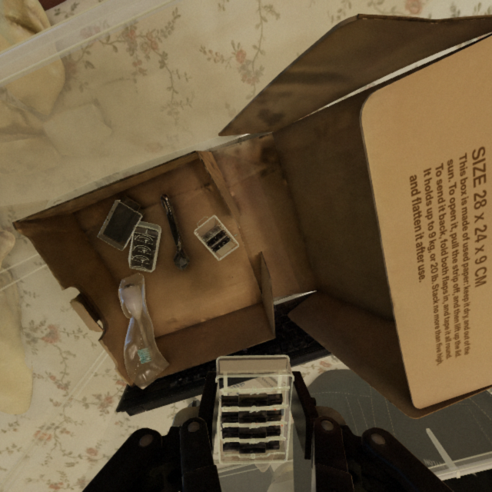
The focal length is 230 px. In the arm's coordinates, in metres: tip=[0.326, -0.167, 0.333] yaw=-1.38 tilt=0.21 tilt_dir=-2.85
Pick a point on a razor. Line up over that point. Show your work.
Razor: at (181, 264)
Going straight down, the gripper lands at: (240, 252)
Offset right in the picture ~ -0.101 m
Offset up in the picture ~ -0.015 m
Picture right, in the arm's axes = (cos(yaw), sin(yaw)) = (cos(-1.38), sin(-1.38)) = (0.190, -0.982)
Picture up, in the arm's axes = (-sin(yaw), cos(yaw)) = (0.982, 0.190)
Move = offset right * picture right + offset up * picture up = -0.101 * (0.190, -0.982) + (-0.015) * (0.982, 0.190) = (-0.034, 0.096) m
Goal = tip + move = (0.326, -0.167) + (-0.034, 0.096) = (0.292, -0.071) m
Distance to move = sqrt((-0.034)**2 + 0.096**2) = 0.102 m
Lined up before the move (within 0.02 m)? 0.102 >= 0.02, so no
